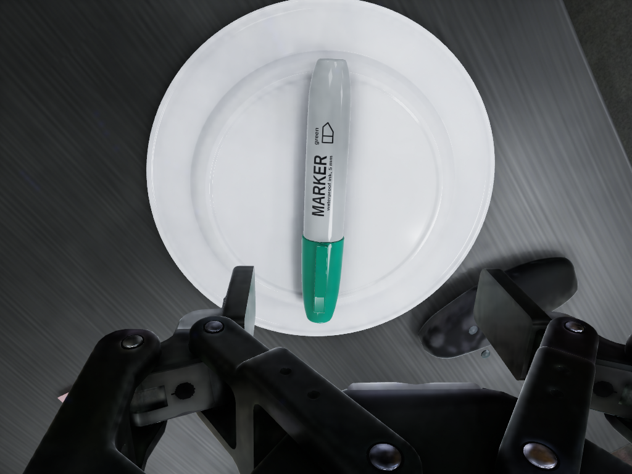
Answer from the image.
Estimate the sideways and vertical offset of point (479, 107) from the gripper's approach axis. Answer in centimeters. right 7.3, up 5.4
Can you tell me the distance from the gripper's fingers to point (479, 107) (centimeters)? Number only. 12.2
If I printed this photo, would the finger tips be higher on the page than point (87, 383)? yes
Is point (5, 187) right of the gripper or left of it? left
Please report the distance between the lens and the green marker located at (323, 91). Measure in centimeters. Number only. 19.8
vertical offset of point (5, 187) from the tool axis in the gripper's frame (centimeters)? up 1.4
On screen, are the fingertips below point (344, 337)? no
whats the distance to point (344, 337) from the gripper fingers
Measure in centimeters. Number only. 12.3
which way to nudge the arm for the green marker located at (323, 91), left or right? left
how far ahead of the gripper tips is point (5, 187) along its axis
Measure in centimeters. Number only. 8.4
